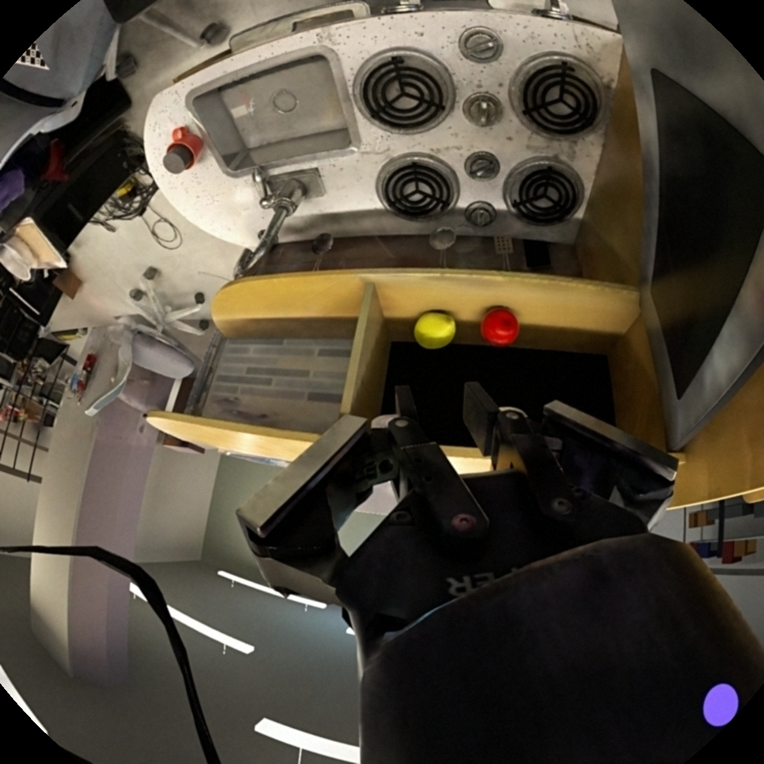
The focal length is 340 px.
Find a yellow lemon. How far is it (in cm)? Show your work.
Position in the image: (430, 324)
Opposite edges: (414, 330), (455, 330)
Apparent span = 455 - 414 = 41 px
Physical span ≈ 4.7 cm
Depth = focal length * physical span / apparent span = 340 * 4.7 / 41 = 39.0 cm
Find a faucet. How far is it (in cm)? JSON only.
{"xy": [252, 261], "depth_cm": 41.7}
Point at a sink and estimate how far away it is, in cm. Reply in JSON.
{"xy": [237, 125], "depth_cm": 42.7}
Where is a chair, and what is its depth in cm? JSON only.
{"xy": [173, 362], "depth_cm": 166.7}
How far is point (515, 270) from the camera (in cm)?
50.0
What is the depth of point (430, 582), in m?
0.061
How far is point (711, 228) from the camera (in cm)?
9.4
